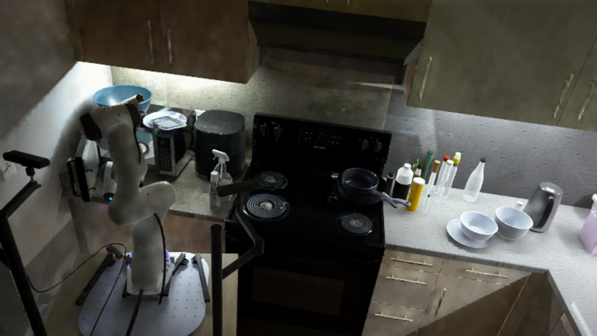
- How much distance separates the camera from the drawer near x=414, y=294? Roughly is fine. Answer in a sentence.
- The depth of the drawer near x=414, y=294 is 226 centimetres.
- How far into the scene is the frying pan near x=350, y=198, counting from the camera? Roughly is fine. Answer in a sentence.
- The range from the camera to the frying pan near x=350, y=198 is 220 centimetres.
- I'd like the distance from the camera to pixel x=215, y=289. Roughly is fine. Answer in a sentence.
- The camera is separated from pixel x=215, y=289 by 144 centimetres.
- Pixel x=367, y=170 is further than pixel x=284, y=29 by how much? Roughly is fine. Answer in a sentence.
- From the camera, pixel x=367, y=170 is more distant than pixel x=284, y=29 by 48 centimetres.
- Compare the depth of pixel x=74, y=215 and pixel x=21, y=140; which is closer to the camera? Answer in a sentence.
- Between pixel x=74, y=215 and pixel x=21, y=140, the lens is nearest to pixel x=21, y=140.
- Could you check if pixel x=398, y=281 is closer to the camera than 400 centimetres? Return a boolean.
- true
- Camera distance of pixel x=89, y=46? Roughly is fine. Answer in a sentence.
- Pixel x=89, y=46 is at a depth of 208 centimetres.
